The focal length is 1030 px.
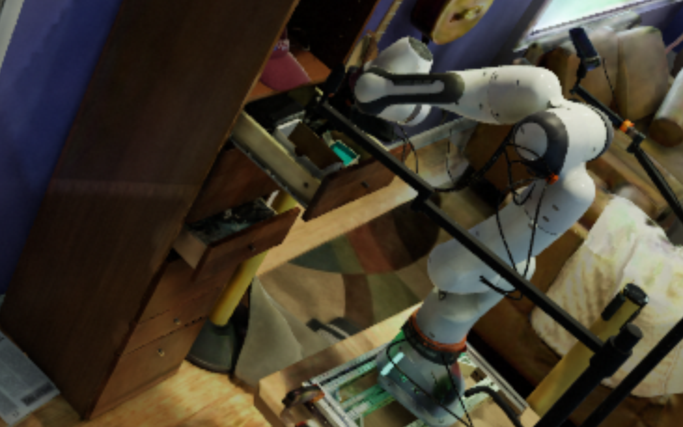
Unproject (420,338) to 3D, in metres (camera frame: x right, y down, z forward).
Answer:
(0.164, 0.260, 2.145)

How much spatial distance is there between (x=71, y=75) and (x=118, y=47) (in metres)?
0.130

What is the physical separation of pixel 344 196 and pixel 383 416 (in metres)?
0.480

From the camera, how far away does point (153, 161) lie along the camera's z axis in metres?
2.365

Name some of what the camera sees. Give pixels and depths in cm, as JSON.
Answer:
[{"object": "open box", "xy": [331, 163], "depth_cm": 226.1}, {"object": "drawer", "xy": [299, 187], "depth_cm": 219.1}, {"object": "newspaper page", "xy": [15, 385], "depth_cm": 271.8}]

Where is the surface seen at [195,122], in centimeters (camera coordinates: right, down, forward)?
(-32.4, -20.2, 226.6)

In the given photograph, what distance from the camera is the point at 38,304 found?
2740 millimetres

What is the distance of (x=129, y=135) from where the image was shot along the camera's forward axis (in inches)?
93.97

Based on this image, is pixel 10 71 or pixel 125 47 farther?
pixel 125 47

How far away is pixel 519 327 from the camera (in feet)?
11.327

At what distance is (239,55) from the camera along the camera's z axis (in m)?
2.151

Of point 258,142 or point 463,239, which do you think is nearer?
point 463,239

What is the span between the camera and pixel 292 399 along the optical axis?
200.8cm

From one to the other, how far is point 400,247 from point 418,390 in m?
1.926

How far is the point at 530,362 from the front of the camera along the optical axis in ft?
11.383

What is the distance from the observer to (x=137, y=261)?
8.134 ft

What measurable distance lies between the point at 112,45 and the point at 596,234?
1.624 meters
